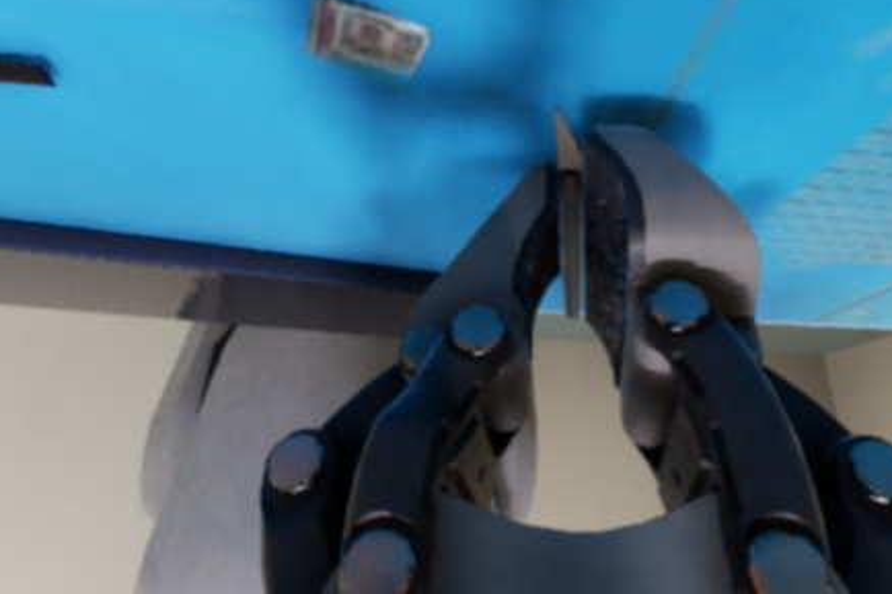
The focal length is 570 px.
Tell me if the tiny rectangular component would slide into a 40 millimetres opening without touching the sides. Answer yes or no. Yes
